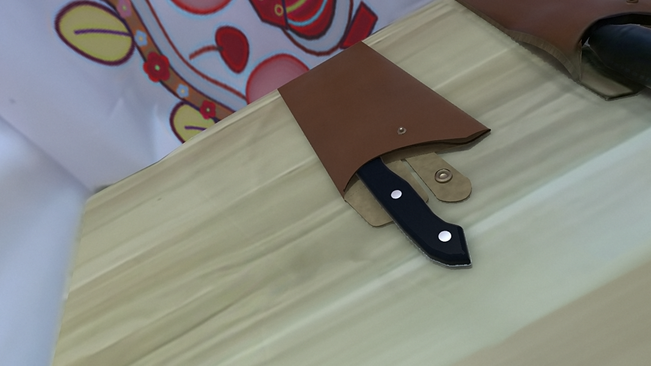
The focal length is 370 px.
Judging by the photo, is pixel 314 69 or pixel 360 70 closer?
pixel 360 70

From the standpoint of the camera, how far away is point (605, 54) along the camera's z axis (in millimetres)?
266

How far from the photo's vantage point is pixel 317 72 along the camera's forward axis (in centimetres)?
43.2

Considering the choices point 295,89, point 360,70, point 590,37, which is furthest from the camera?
point 295,89

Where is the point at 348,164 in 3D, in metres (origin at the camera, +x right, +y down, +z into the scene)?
(0.018, -0.015, 0.303)

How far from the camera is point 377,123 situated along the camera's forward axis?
1.051 feet

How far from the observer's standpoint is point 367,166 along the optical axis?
11.55 inches

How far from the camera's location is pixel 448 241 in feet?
0.740

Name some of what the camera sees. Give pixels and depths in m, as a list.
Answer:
- brown leather blade guard (345,105): 0.360 m
- cleaver (426,227): 0.238 m

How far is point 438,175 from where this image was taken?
0.269 m

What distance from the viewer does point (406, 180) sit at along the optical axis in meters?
0.280

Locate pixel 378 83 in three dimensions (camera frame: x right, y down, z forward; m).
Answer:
(0.052, -0.097, 0.365)

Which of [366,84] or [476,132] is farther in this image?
[366,84]

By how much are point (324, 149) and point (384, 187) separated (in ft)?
0.265

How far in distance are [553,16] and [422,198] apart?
199 mm

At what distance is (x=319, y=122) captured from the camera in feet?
1.183

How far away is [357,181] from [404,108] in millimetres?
80

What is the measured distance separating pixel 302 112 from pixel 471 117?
0.170 meters
